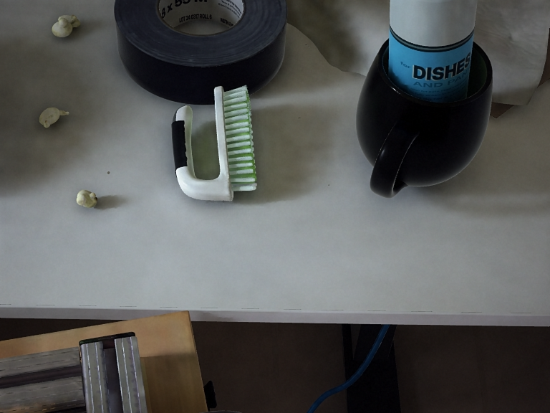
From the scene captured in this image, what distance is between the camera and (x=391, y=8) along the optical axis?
0.67 meters

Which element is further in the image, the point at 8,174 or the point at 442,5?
the point at 8,174

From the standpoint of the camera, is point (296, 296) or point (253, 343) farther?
point (253, 343)

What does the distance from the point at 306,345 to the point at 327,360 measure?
0.145 feet

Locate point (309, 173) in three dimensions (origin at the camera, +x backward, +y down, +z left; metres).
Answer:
(-0.775, -0.027, -0.029)

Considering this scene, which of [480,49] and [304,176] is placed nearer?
[480,49]

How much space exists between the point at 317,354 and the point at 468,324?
0.83 meters

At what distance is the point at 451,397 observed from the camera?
1487mm

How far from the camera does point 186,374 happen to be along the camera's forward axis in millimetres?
649

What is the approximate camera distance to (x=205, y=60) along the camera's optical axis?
78.5cm

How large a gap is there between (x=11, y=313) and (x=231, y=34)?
0.999 feet

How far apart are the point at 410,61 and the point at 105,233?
27.0cm

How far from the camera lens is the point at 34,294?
27.04 inches

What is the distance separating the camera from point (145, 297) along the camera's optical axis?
0.69m

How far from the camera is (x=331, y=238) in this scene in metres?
0.73

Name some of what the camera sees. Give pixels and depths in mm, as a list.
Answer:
- white green brush (236, 171): 739 mm
- black mug (392, 122): 700 mm

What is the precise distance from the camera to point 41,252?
71.1 centimetres

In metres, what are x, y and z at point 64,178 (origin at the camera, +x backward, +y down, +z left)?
(-0.758, -0.023, 0.173)
